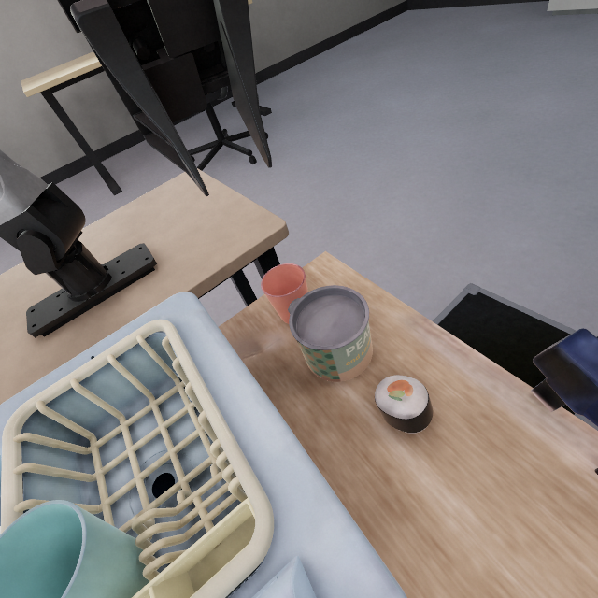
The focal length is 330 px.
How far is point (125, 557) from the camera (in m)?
0.17
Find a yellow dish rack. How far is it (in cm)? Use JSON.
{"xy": [232, 550], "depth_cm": 18.6}
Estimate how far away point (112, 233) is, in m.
0.64
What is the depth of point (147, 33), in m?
0.23
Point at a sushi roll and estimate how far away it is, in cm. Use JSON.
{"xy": [399, 404], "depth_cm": 23.1}
